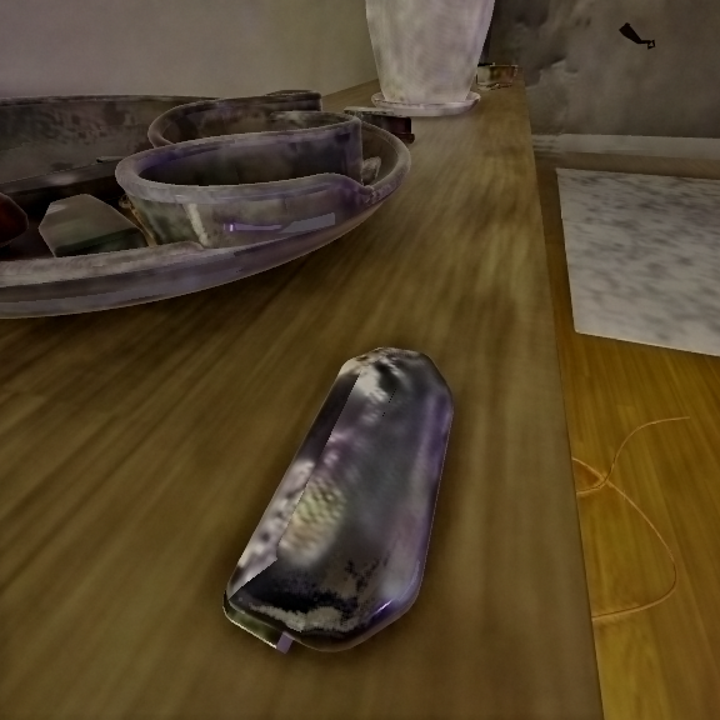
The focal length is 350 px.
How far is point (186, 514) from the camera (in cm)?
8.2
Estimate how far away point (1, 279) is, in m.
0.081
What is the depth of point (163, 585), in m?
0.071
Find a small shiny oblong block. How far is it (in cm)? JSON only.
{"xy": [314, 553], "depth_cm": 6.1}
